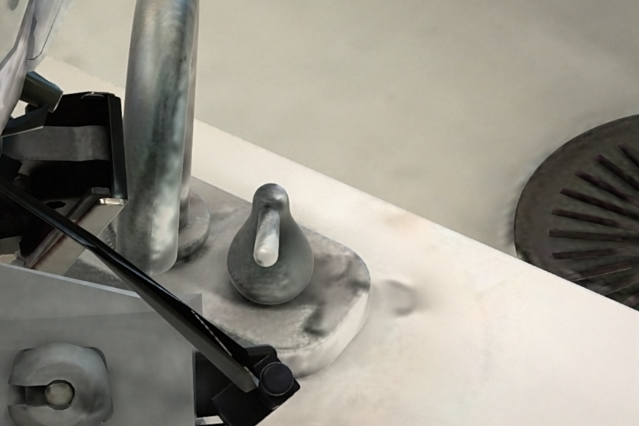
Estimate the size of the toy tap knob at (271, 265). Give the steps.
Actual size ~ 3.4 cm
Edges: (249, 215), (287, 301)
Size in the image = sqrt((287 - 249)**2 + (301 - 215)**2) = 94 px
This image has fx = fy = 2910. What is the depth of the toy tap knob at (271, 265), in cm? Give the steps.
Distance = focal length * actual size / size in the image = 2910 * 3.4 / 94 = 105.3 cm
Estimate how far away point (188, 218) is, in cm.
102.9
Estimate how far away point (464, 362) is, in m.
1.01
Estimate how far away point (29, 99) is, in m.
0.66
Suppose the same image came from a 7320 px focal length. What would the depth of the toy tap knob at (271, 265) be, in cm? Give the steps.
Distance = focal length * actual size / size in the image = 7320 * 3.4 / 94 = 264.8 cm
